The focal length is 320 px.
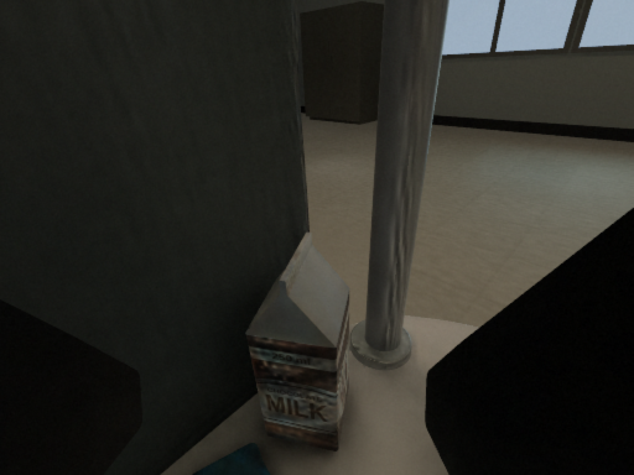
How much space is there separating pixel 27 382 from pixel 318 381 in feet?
0.358

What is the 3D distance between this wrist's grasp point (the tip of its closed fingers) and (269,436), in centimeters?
12.3

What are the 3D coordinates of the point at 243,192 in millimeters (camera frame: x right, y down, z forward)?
(-32, -20, 138)

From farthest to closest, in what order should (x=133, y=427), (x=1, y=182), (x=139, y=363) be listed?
(x=139, y=363) > (x=1, y=182) > (x=133, y=427)

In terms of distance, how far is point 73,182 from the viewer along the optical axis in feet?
0.307

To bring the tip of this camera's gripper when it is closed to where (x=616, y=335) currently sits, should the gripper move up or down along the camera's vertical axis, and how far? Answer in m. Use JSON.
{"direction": "up", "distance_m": 0.024}

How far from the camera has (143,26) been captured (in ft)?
0.309

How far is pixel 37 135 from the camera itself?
8.5 cm

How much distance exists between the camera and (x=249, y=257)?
0.499 ft

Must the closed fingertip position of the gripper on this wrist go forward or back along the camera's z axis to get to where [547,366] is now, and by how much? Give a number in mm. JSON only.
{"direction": "back", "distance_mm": 32}

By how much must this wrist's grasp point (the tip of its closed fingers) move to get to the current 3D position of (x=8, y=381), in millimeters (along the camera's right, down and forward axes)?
(-29, -15, -27)

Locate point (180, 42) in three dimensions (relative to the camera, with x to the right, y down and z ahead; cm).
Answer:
(-4.4, -6.3, 10.3)

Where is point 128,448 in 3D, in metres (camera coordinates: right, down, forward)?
(-0.081, 0.090, 0.136)

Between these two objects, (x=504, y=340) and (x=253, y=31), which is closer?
(x=504, y=340)

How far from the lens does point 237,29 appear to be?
11.4 cm

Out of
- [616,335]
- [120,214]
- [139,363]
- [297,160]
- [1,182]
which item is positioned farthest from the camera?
[297,160]

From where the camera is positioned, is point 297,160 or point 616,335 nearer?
point 616,335

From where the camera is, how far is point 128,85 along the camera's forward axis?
96 millimetres

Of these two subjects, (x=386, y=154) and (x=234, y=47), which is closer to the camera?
(x=234, y=47)

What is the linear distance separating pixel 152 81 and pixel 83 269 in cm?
6.4

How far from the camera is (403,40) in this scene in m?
0.120

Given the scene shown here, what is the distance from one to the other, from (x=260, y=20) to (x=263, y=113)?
0.033 meters

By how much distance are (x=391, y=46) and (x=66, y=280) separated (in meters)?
0.141

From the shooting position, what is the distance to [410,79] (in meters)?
0.125

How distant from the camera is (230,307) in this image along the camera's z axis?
0.153 m

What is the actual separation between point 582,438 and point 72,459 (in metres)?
0.063

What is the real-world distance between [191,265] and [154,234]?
2.1cm
